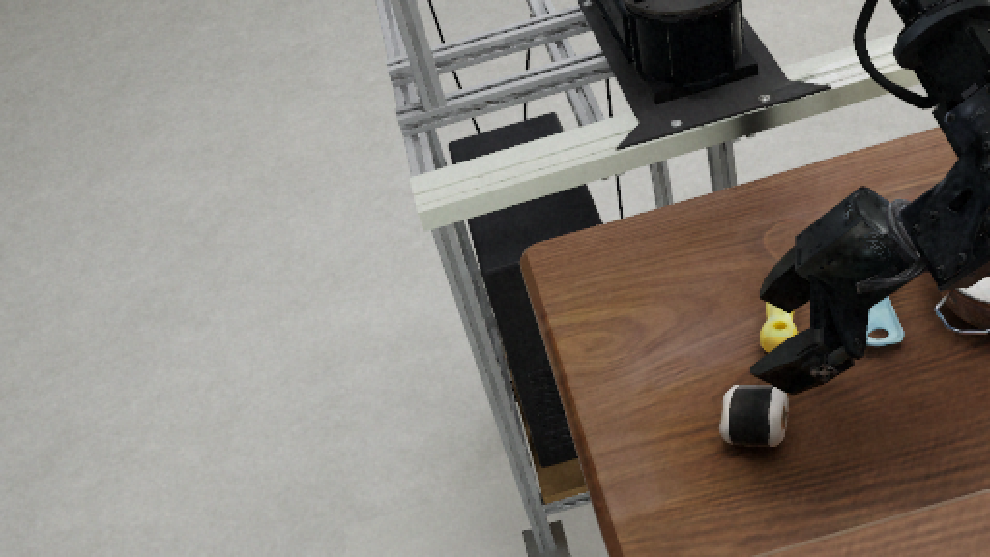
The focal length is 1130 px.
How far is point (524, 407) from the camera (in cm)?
122.3
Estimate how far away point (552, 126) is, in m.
1.267
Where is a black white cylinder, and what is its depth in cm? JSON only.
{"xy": [762, 414], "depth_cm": 64.8}
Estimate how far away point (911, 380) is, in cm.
68.0
